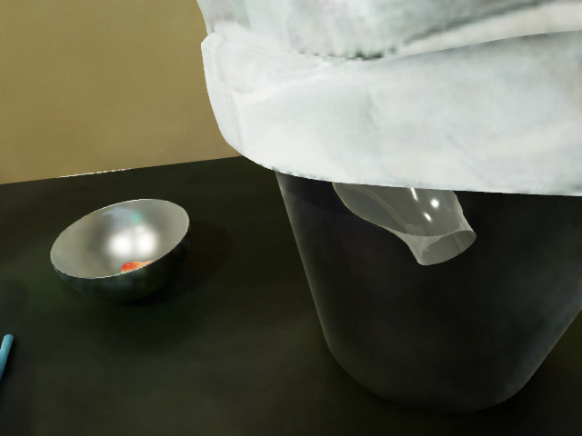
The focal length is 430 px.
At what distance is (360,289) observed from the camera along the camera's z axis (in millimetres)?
227

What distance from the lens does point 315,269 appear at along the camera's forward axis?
0.844 feet

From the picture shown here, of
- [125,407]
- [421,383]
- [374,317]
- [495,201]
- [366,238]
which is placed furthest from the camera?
[125,407]

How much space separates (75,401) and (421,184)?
1.000 ft

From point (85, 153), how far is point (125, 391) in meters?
0.426

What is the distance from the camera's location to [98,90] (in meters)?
0.584

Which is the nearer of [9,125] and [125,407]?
[125,407]

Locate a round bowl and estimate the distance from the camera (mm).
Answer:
[95,253], 426 mm

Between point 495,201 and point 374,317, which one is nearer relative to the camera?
point 495,201

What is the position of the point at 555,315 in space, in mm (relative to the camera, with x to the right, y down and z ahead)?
(134, 50, 217)

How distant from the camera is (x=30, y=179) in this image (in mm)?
645

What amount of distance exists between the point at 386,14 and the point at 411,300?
0.454 ft

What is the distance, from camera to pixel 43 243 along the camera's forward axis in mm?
494

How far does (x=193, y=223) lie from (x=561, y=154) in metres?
0.429

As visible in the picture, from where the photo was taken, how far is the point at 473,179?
0.131 m

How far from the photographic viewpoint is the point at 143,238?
447 millimetres

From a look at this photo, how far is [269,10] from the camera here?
138mm

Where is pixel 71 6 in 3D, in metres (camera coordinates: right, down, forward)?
(-0.272, -0.262, 0.527)
